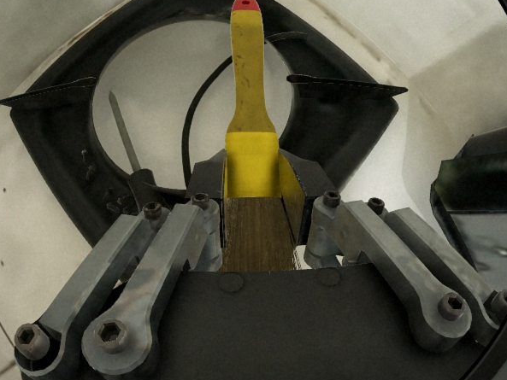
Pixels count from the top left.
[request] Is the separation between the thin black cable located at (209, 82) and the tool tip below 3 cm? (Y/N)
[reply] N
